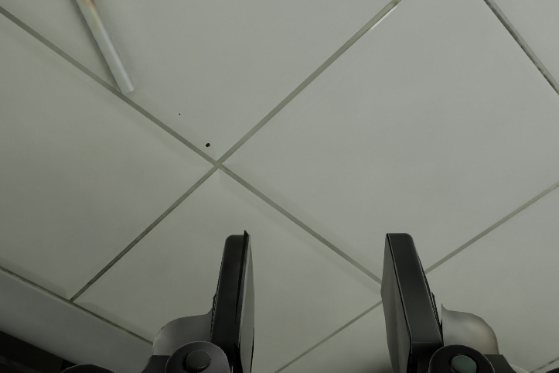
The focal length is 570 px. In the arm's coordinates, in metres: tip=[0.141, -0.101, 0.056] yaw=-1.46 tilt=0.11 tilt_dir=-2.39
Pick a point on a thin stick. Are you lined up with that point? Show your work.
Thin stick: at (108, 47)
Going straight down, the gripper lands at: (297, 119)
Gap right in the image ≈ -0.063 m
Gap up in the image ≈ 0.032 m
Image right, in the arm's axes = (cos(yaw), sin(yaw)) = (cos(-1.46), sin(-1.46)) = (0.111, -0.994)
Image up, in the arm's axes = (-sin(yaw), cos(yaw)) = (0.994, 0.111)
Move = gap right × image right + gap up × image up = -0.063 × (0.111, -0.994) + 0.032 × (0.994, 0.111) = (0.025, 0.066) m
Target = tip + move = (0.141, -0.101) + (0.025, 0.066) = (0.166, -0.035) m
Distance to move = √(0.025² + 0.066²) = 0.071 m
Lined up (within 0.02 m)? 0.071 ≥ 0.02, so no
